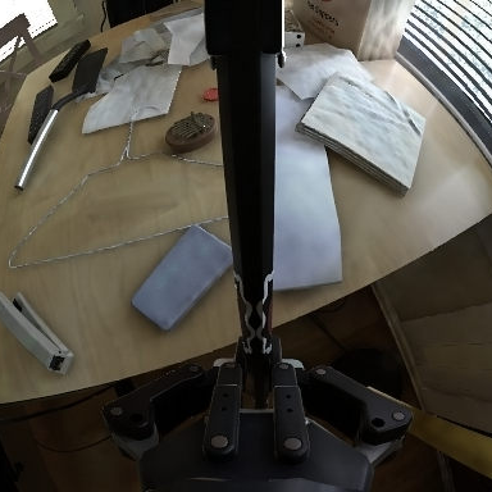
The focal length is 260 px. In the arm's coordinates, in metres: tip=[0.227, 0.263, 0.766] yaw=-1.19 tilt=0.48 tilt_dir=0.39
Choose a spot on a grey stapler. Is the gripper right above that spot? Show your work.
Grey stapler: pixel (50, 347)
Where the gripper would land: (263, 338)
Gap right in the picture ≈ -0.233 m
Gap up in the picture ≈ -0.026 m
Picture right, in the arm's axes = (cos(yaw), sin(yaw)) = (cos(-1.19), sin(-1.19)) = (0.372, -0.928)
Picture up, in the arm's axes = (-sin(yaw), cos(yaw)) = (0.928, 0.372)
Move = gap right * picture right + gap up * picture up = -0.233 * (0.372, -0.928) + (-0.026) * (0.928, 0.372) = (-0.111, 0.207) m
Target = tip + move = (0.227, 0.263) + (-0.111, 0.207) = (0.116, 0.470) m
Length of the move = sqrt((-0.111)^2 + 0.207^2) = 0.235 m
Lined up (within 0.02 m)? 0.235 >= 0.02, so no
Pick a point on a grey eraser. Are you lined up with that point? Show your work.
Grey eraser: pixel (165, 303)
Where the gripper would land: (263, 338)
Gap right in the picture ≈ -0.092 m
Gap up in the picture ≈ 0.038 m
Picture right, in the arm's axes = (cos(yaw), sin(yaw)) = (cos(-1.19), sin(-1.19)) = (0.372, -0.928)
Picture up, in the arm's axes = (-sin(yaw), cos(yaw)) = (0.928, 0.372)
Move = gap right * picture right + gap up * picture up = -0.092 * (0.372, -0.928) + 0.038 * (0.928, 0.372) = (0.001, 0.100) m
Target = tip + move = (0.227, 0.263) + (0.001, 0.100) = (0.228, 0.363) m
Length of the move = sqrt(0.001^2 + 0.100^2) = 0.100 m
Lined up (within 0.02 m)? 0.100 >= 0.02, so no
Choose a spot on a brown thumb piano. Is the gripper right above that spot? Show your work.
Brown thumb piano: pixel (176, 137)
Where the gripper would land: (263, 338)
Gap right in the picture ≈ -0.109 m
Gap up in the picture ≈ 0.243 m
Picture right, in the arm's axes = (cos(yaw), sin(yaw)) = (cos(-1.19), sin(-1.19)) = (0.372, -0.928)
Picture up, in the arm's axes = (-sin(yaw), cos(yaw)) = (0.928, 0.372)
Move = gap right * picture right + gap up * picture up = -0.109 * (0.372, -0.928) + 0.243 * (0.928, 0.372) = (0.185, 0.192) m
Target = tip + move = (0.227, 0.263) + (0.185, 0.192) = (0.412, 0.455) m
Length of the move = sqrt(0.185^2 + 0.192^2) = 0.267 m
Lined up (within 0.02 m)? 0.267 >= 0.02, so no
